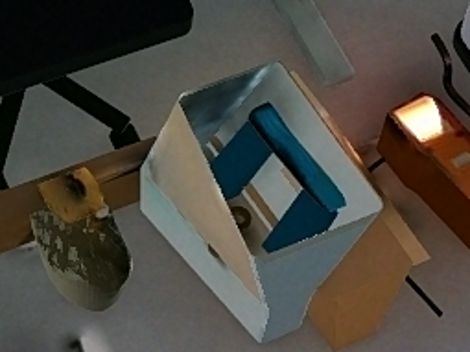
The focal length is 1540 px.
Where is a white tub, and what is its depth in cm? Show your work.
Pixel: (177, 168)
Endpoints: (177, 97), (331, 271)
Size in pixels = √((331 − 177)² + (271 − 97)²) = 232 px
Actual size ≈ 38.1 cm
Distance from the camera = focal length × actual size / size in pixels = 1540 × 38.1 / 232 = 252.9 cm
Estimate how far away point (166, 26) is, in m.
2.400
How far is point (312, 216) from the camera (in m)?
2.526
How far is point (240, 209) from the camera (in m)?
2.621
